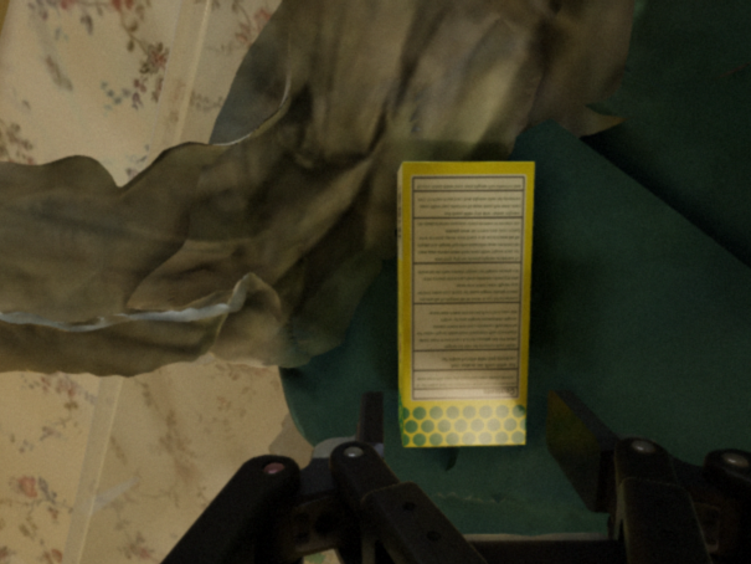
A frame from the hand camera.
What is the remaining forward travel for the fingers to reach the yellow box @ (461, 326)?
Answer:
7 millimetres.
Which is closer to the gripper's fingertips, pixel (546, 345) or pixel (349, 355)?
Answer:
Pixel (546, 345).
How far are the gripper fingertips from pixel (302, 318)?
Answer:
85 millimetres.
From the camera's perspective on the wrist, up or down to point at the yellow box?
Answer:
Up.
